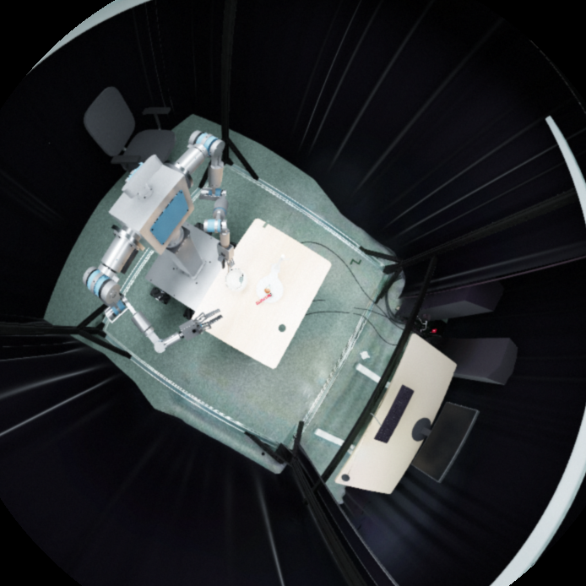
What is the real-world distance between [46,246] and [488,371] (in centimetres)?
390.2

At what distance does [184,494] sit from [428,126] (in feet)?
8.802

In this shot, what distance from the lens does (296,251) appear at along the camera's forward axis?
158.8 cm

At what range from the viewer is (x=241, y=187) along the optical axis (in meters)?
2.247

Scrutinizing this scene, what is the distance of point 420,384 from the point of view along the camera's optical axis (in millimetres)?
1526

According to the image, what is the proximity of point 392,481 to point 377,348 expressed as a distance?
129.4 centimetres

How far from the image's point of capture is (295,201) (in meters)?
2.286

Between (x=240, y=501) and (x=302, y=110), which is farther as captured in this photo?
(x=302, y=110)

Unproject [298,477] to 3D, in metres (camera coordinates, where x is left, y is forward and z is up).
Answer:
(-0.038, 1.465, -1.384)

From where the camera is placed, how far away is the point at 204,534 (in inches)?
28.61

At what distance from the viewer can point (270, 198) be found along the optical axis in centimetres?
229.2

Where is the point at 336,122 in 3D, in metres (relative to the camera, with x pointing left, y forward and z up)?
(-0.351, 1.647, 1.413)

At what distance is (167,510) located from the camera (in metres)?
0.748

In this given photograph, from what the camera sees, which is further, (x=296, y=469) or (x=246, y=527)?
(x=296, y=469)

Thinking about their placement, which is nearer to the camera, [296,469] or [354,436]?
[354,436]

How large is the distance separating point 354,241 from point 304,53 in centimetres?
182.7

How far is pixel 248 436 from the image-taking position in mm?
1862
